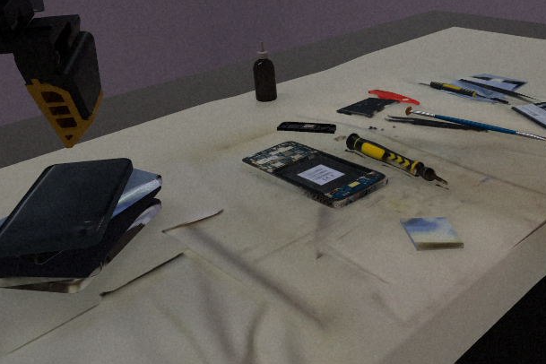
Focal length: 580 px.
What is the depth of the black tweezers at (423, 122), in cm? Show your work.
Physical size: about 11.8 cm
Endpoints: (384, 118), (488, 130)
Size in the image = sqrt((488 - 384)^2 + (130 - 118)^2) = 105 px
Distance = focal length * physical size / size in the image = 580 * 11.8 / 105 = 65.2 cm
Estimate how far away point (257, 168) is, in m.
0.562
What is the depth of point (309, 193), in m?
0.515
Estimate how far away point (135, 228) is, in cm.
47.1
